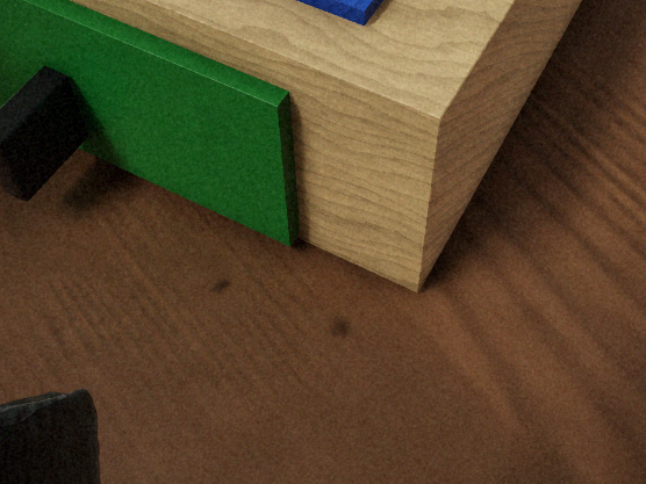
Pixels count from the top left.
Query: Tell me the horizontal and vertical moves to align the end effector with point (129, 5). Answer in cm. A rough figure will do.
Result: 6cm to the left, 3cm up
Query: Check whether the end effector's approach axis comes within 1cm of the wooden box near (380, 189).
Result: No
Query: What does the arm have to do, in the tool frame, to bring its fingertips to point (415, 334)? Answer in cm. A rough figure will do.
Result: 1cm to the right, 7cm down, 17cm forward
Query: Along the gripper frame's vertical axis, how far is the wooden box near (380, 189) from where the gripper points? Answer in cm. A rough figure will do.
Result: 2cm down
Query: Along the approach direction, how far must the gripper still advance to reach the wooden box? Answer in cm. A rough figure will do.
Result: 16cm
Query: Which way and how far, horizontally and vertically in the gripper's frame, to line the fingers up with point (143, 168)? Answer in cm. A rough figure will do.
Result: 7cm to the left, 3cm down
